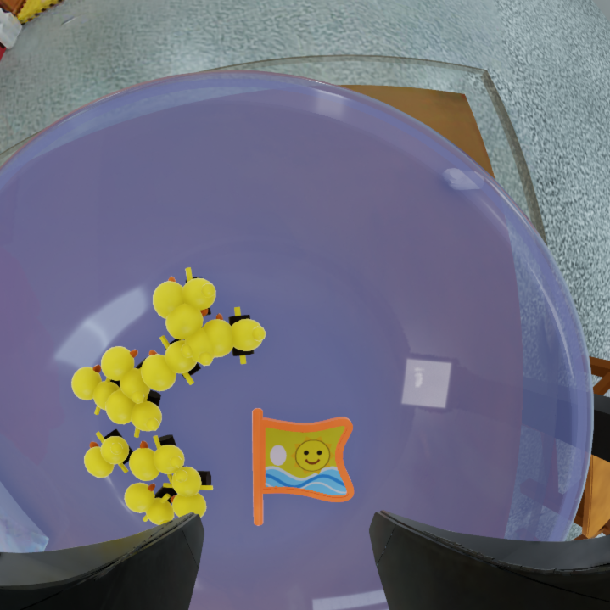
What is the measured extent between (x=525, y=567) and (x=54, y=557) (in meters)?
0.069

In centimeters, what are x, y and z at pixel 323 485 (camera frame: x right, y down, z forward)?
(0.9, 8.0, 12.7)

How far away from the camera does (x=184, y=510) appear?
0.352 feet

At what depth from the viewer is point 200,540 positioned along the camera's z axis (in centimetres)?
7.7

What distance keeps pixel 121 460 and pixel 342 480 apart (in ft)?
0.328

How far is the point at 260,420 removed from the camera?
12.7 centimetres

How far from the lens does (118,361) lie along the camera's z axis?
111 millimetres

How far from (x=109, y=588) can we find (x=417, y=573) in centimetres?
6.3

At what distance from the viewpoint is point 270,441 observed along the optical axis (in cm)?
12.7

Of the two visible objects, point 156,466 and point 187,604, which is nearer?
point 187,604

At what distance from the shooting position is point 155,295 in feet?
0.371

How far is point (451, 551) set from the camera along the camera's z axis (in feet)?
0.138

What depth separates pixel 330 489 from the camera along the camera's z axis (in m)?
0.127

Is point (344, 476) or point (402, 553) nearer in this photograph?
point (402, 553)

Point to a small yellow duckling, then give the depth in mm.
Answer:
[177, 321], 111 mm

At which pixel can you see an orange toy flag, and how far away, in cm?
[302, 445], 12.8 cm

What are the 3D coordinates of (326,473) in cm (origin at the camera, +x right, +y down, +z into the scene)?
(1.0, 7.4, 12.7)

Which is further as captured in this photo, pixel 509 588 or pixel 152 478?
pixel 152 478

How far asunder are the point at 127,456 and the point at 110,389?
0.033m
